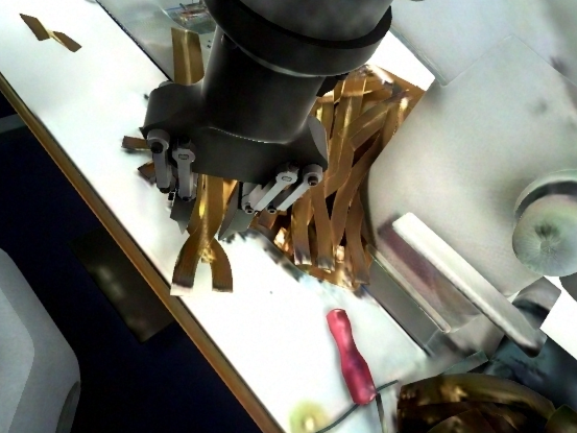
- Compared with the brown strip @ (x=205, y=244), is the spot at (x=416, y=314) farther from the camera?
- Yes.
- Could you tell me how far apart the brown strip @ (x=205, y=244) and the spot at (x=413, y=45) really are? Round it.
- 0.20 metres.
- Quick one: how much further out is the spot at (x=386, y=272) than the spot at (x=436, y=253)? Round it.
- 0.08 metres.
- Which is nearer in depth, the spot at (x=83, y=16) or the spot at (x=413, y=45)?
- The spot at (x=413, y=45).
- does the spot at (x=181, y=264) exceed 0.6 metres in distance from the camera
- No.
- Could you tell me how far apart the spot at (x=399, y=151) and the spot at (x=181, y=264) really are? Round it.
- 0.19 metres.
